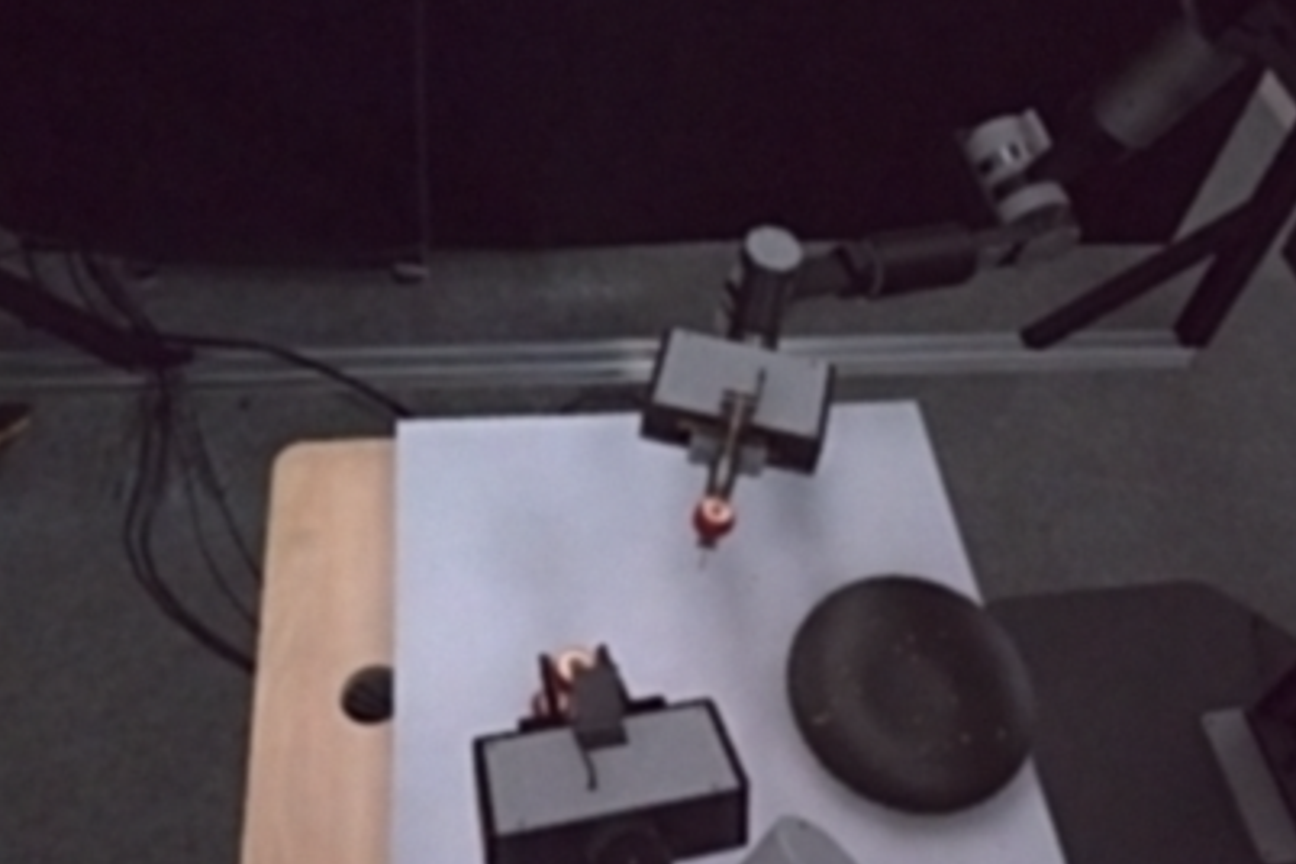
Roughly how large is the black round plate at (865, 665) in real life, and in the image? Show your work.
Real size ≈ 20.9 cm
Edges: (818, 602), (1005, 789)
Apparent size = √((1005 - 818)² + (789 - 602)²) = 264 px
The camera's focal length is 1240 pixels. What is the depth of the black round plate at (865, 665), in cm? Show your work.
Distance from the camera = focal length × real size / apparent size = 1240 × 20.9 / 264 = 98.2 cm
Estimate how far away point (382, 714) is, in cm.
155.6
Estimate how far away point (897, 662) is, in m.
1.037
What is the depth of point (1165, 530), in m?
2.015
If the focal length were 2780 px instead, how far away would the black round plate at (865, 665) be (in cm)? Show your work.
Distance from the camera = focal length × real size / apparent size = 2780 × 20.9 / 264 = 220.1 cm
